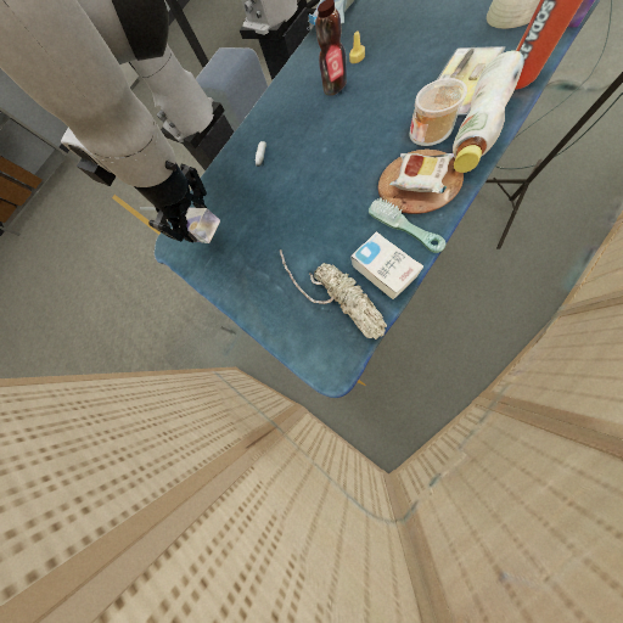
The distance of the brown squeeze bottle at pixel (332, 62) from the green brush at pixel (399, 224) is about 46.6 cm.
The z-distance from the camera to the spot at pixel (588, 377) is 53.9 cm.
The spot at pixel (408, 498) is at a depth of 68.7 cm.
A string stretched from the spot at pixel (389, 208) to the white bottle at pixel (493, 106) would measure 22.6 cm.
